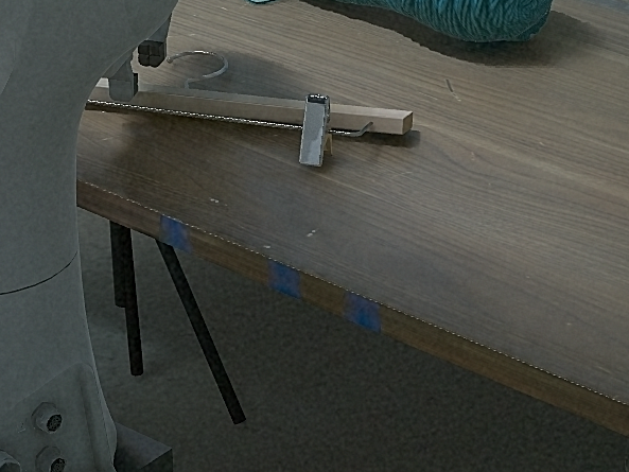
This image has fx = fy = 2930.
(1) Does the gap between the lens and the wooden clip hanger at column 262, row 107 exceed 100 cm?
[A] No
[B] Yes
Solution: B
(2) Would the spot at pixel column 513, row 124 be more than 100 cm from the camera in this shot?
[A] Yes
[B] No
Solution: A
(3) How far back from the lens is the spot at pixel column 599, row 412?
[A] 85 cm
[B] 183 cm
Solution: B
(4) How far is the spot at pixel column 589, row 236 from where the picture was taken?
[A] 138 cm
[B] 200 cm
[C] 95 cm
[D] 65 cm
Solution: B
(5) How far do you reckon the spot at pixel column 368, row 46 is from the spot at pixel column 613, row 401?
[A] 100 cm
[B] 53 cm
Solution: B
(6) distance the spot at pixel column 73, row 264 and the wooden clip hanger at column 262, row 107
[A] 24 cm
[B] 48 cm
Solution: B
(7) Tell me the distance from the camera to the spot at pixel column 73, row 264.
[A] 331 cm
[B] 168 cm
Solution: B
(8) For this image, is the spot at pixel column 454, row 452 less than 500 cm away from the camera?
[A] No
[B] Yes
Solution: B
